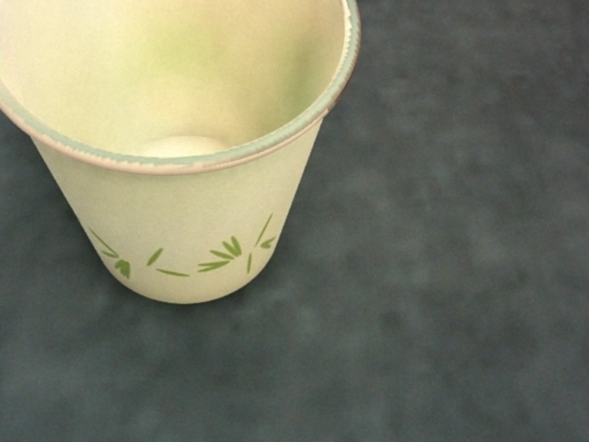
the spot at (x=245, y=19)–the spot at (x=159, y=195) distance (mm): 67
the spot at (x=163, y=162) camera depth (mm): 140
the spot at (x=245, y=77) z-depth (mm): 215
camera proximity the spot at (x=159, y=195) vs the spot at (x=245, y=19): spot at (x=159, y=195)
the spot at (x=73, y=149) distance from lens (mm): 141
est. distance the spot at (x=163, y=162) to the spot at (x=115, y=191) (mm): 20
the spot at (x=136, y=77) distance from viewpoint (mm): 215
